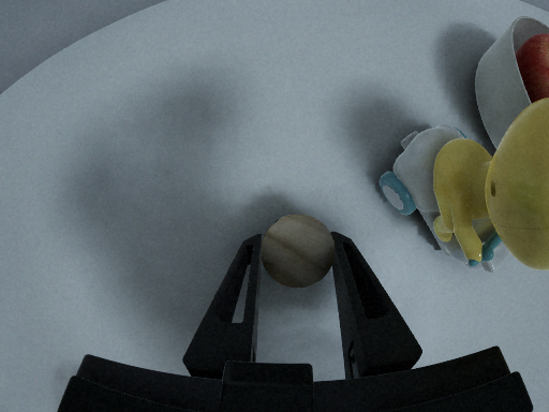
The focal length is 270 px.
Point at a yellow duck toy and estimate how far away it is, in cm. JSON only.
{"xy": [433, 174], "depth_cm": 10.7}
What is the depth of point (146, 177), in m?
0.152
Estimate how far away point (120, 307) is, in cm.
15.0
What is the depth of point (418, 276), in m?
0.143
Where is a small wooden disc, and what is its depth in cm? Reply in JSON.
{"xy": [309, 241], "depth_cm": 11.0}
